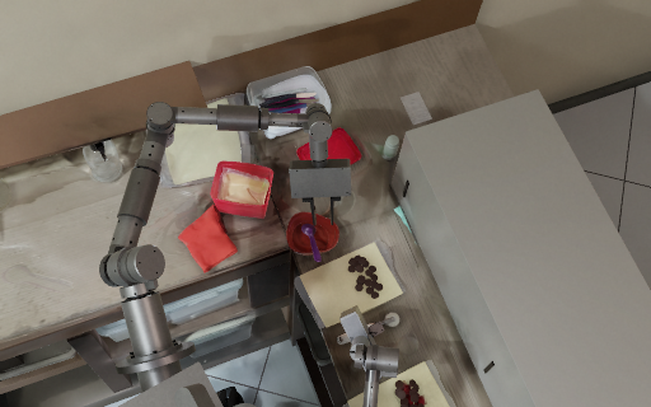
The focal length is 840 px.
(1) Report the depth value at the pale yellow sheet near 322,299.
Solution: Roughly 2.24 metres from the viewpoint.
(2) Range to the red folded cloth near 202,238?
Solution: Its depth is about 2.26 metres.
(3) camera to the red plastic container near 232,207 distance pls
Solution: It's roughly 2.27 metres from the lens.
(4) I'm checking: the translucent plastic utensil tub near 275,82 further than 4.1 metres from the camera?
Solution: nope
(5) Distance of the red plastic container near 232,207 relative to point 454,309?
Solution: 0.65 metres
(6) How far from the camera would you say the red bowl near 300,239 is?
Solution: It's 2.29 metres away.
(7) whether point 131,358 is farther from the viewer than point 415,131
Solution: nope
